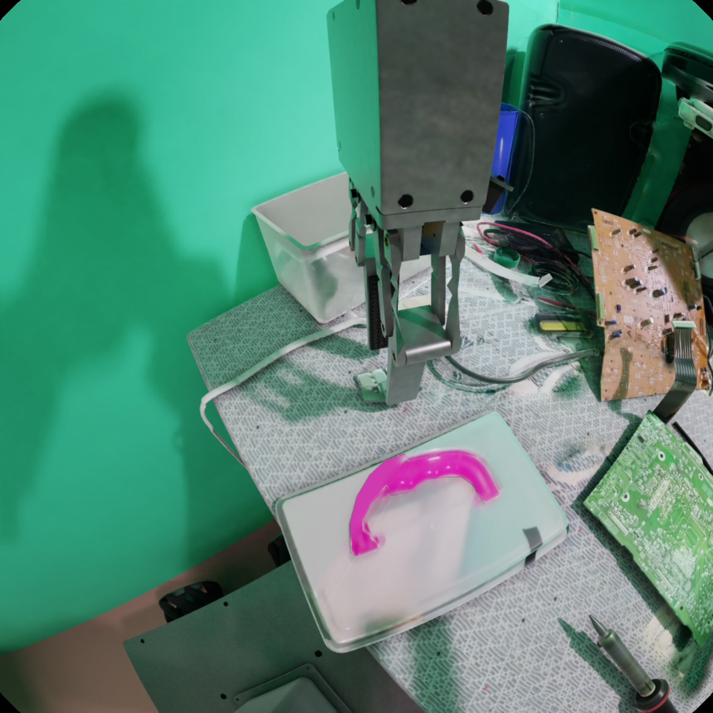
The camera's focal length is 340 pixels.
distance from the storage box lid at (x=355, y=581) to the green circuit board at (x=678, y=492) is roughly 255 mm
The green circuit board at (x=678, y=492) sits 164 mm from the camera.
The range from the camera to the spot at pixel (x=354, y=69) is 85 mm.
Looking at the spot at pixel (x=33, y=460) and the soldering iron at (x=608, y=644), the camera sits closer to the soldering iron at (x=608, y=644).
